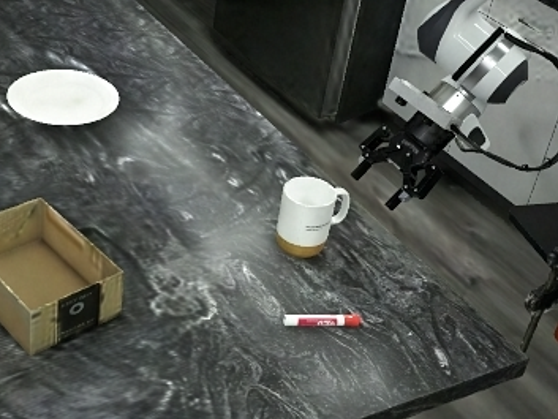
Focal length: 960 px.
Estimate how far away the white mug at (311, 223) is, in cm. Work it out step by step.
Actual size: about 13.5 cm
Opposite edges: (306, 257), (319, 178)
Size in pixels = sqrt((319 - 306)^2 + (257 - 178)^2) = 80 px
Distance from the camera = focal length * actual size / size in pixels = 960 * 13.5 / 80 = 162.0 cm
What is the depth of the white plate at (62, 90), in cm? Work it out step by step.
Actual size: about 23.0 cm
Opposite edges: (6, 97), (118, 97)
Size in pixels = 118 - 6 = 112 px
Distance from the camera = focal length * actual size / size in pixels = 960 * 23.0 / 112 = 197.1 cm
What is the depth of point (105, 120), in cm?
195.4
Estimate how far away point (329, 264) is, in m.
1.625
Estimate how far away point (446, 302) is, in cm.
156.7
